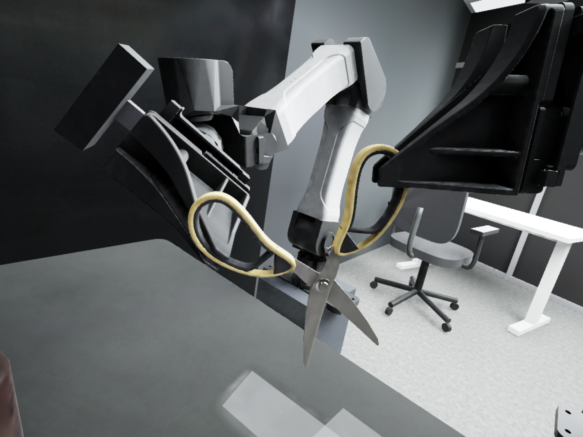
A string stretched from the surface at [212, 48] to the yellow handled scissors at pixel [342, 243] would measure 140.9 cm.
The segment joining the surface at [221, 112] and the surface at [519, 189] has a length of 27.3 cm.
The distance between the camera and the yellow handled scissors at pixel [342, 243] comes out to 22.1 cm.
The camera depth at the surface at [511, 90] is 18.0 cm.
